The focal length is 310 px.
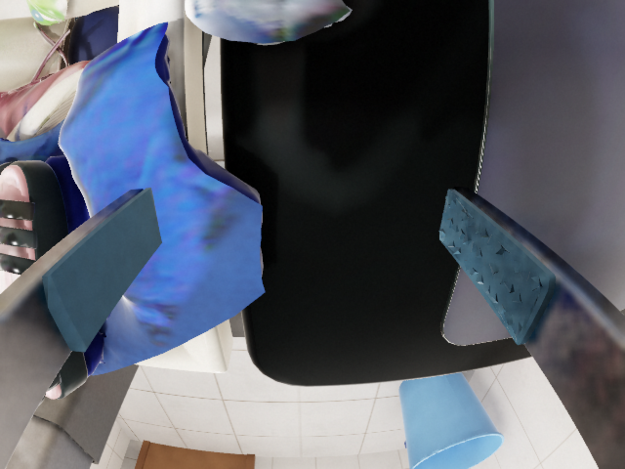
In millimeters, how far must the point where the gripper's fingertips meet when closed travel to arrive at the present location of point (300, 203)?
92

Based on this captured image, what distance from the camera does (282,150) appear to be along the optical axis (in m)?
0.173

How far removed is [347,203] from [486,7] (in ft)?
0.513

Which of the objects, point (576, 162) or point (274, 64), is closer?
point (274, 64)

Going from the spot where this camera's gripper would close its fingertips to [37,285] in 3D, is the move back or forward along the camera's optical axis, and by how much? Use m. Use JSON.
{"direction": "back", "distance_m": 0.053}

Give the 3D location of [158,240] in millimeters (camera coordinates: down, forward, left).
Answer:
(2, 97, 52)

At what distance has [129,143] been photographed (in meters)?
0.125

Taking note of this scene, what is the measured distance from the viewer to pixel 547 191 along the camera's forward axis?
0.610 ft

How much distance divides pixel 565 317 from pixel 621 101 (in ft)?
0.871

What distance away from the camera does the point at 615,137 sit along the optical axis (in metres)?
0.165

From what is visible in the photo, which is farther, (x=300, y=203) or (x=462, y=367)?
(x=462, y=367)

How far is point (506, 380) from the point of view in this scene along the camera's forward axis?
1.260 m

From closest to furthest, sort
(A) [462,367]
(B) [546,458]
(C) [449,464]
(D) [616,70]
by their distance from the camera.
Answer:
(D) [616,70]
(A) [462,367]
(B) [546,458]
(C) [449,464]

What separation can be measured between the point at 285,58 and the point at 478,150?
0.424 feet

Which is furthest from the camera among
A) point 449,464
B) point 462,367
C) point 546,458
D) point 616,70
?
point 449,464

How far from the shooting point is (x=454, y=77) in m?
0.156

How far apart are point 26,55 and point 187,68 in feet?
0.641

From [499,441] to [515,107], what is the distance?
1665 mm

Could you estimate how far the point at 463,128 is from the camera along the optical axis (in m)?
0.170

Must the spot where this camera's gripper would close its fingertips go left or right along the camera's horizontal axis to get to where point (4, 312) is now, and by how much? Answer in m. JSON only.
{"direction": "left", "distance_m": 0.049}

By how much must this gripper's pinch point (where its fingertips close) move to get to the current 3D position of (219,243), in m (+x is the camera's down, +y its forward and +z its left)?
(0.011, 0.062, 0.044)

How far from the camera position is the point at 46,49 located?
0.548ft

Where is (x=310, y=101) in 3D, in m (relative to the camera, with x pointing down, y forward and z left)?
(-0.073, 0.162, 0.001)

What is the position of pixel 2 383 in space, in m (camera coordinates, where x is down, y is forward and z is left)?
(0.025, 0.030, 0.052)

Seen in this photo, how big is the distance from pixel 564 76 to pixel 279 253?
0.778ft

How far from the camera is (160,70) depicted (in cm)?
11.4
